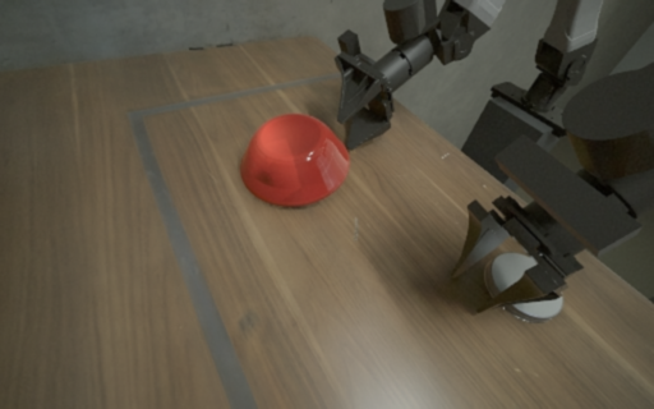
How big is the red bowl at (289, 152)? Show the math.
Physical size ≈ 13.7 cm
Edges: (258, 197), (328, 127)
Apparent size = √((328 - 258)² + (197 - 127)²) = 99 px
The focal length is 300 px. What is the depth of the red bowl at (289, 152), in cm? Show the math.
Distance = focal length · physical size / apparent size = 300 · 13.7 / 99 = 41.5 cm
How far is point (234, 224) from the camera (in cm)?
37.9
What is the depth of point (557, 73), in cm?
57.0
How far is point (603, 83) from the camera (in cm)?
21.1
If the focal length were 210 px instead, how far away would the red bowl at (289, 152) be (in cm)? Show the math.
Distance = focal length · physical size / apparent size = 210 · 13.7 / 99 = 29.1 cm
